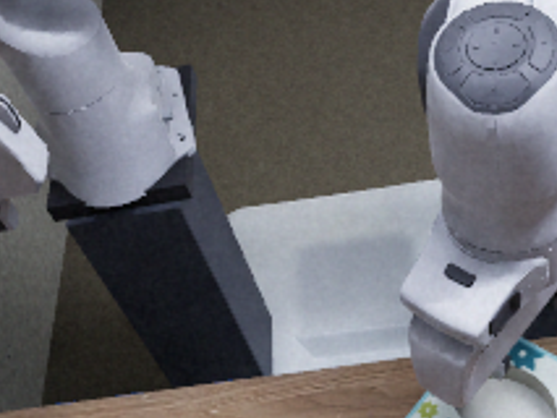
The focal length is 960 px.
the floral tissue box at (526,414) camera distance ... 2.4 feet.
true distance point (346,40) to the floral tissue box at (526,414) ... 6.1 feet.
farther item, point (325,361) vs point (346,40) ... Point (346,40).
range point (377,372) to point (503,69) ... 1.5 feet.
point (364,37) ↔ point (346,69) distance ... 0.4 feet.
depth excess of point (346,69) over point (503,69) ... 6.3 feet.
